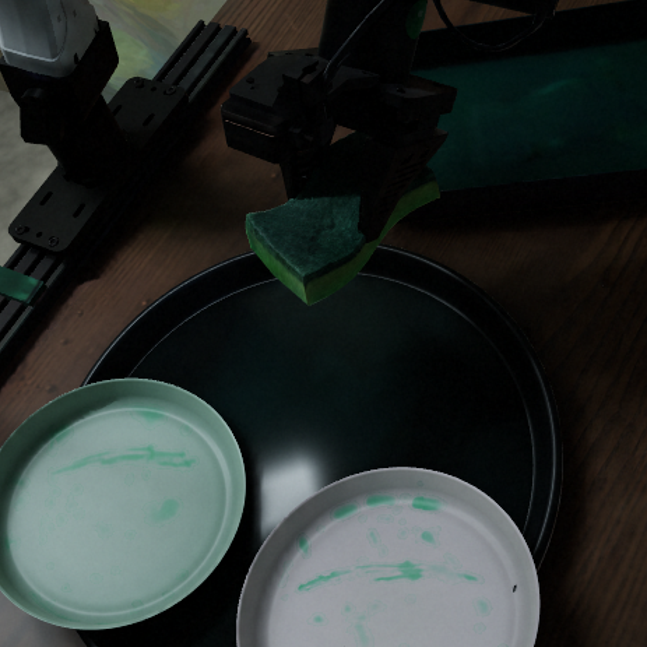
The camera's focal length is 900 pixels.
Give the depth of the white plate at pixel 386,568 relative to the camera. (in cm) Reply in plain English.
The range from the camera to the white plate at pixel 386,568 is 57.1 centimeters.

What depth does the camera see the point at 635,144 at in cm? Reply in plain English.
The distance from the camera to the point at 635,144 is 71.3 centimeters.

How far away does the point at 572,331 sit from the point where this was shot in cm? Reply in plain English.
The camera is separated from the point at 572,331 by 64.9 centimeters.

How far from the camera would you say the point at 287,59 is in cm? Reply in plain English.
Measured from the camera, the point at 287,59 is 50.3 centimeters away.

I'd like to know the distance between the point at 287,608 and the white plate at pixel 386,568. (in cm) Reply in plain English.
Measured point to point, the point at 287,608 and the white plate at pixel 386,568 are 6.8 centimeters apart.

